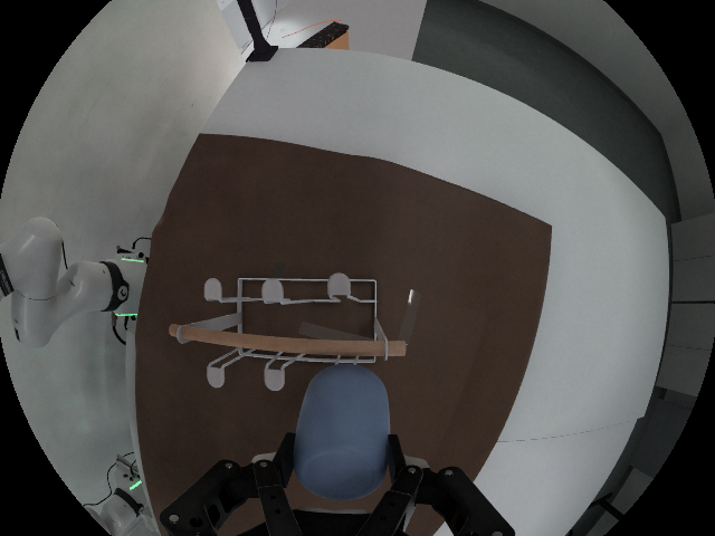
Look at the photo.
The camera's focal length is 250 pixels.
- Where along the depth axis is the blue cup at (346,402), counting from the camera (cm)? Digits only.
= 15.0
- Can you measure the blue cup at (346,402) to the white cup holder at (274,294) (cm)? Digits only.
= 13.1
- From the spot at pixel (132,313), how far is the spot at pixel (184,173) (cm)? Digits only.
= 39.4
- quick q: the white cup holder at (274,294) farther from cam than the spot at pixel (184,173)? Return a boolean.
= false
